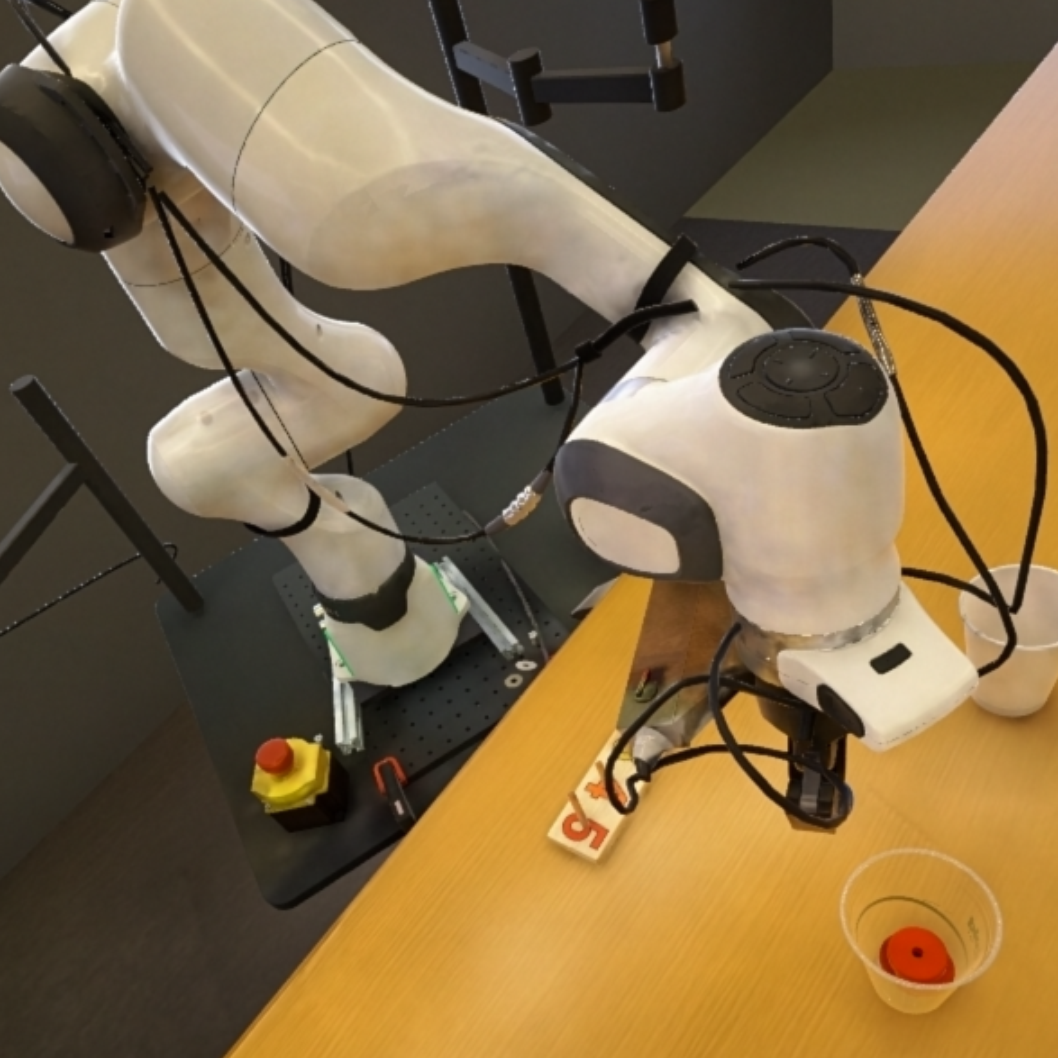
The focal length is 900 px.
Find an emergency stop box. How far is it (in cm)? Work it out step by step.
Location: (319, 781)
Edge pixels: (252, 783), (347, 789)
Apparent size = sqrt((347 - 252)**2 + (789 - 783)**2) = 95 px
Real size ~ 10.6 cm
Distance from the camera = focal length * real size / apparent size = 900 * 10.6 / 95 = 100.4 cm
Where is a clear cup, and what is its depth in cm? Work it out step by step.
Location: (965, 912)
Edge pixels: (884, 852), (958, 986)
Apparent size = sqrt((958 - 884)**2 + (986 - 852)**2) = 153 px
Real size ~ 9.4 cm
Distance from the camera = focal length * real size / apparent size = 900 * 9.4 / 153 = 55.3 cm
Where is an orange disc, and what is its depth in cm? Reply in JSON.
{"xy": [905, 968], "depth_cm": 61.8}
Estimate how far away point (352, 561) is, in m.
0.939
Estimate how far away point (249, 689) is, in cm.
119.9
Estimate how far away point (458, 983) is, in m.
0.757
